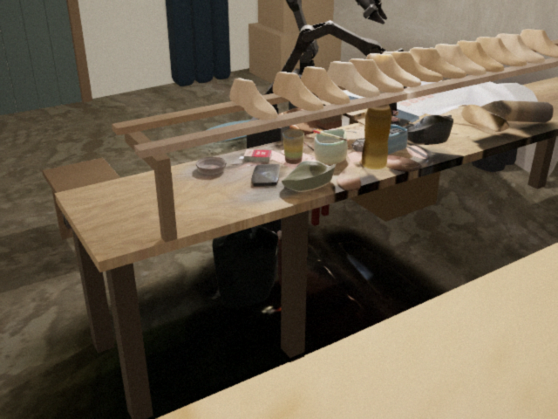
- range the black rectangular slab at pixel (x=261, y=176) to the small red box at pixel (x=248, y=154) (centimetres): 17
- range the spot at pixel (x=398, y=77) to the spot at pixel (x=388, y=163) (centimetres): 29
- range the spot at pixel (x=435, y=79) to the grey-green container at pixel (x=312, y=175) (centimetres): 54
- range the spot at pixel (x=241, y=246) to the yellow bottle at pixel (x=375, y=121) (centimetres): 66
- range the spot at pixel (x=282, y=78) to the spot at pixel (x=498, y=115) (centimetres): 100
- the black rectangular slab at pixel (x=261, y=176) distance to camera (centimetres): 198
